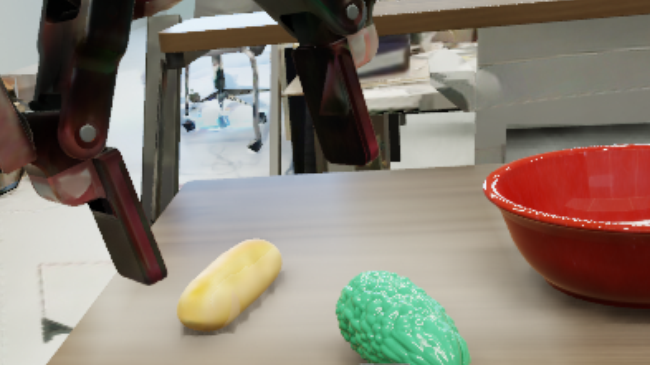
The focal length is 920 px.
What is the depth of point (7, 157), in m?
0.211
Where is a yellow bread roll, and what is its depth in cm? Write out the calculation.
Location: (209, 288)
Edge pixels: (210, 264), (247, 305)
Span in pixels = sqrt((247 - 210)**2 + (305 - 264)**2) = 55 px
Actual span ~ 3.1 cm
Distance = focal length * actual span / span in pixels = 920 * 3.1 / 55 = 51.9 cm
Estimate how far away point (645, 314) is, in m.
0.455
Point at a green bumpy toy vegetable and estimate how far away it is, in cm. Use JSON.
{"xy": [396, 334], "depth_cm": 38.7}
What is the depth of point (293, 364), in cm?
44.1
